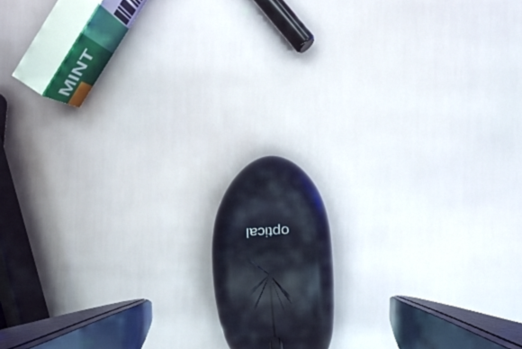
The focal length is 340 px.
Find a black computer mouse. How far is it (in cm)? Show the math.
Position in the image: (292, 252)
Edge pixels: (211, 261), (332, 261)
Size in pixels = 332 − 211 = 121 px
Actual size ≈ 5.6 cm
Distance = focal length × actual size ÷ size in pixels = 340 × 5.6 ÷ 121 = 15.7 cm
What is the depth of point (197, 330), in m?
0.188
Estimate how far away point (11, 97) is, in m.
0.195
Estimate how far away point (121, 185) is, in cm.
19.1
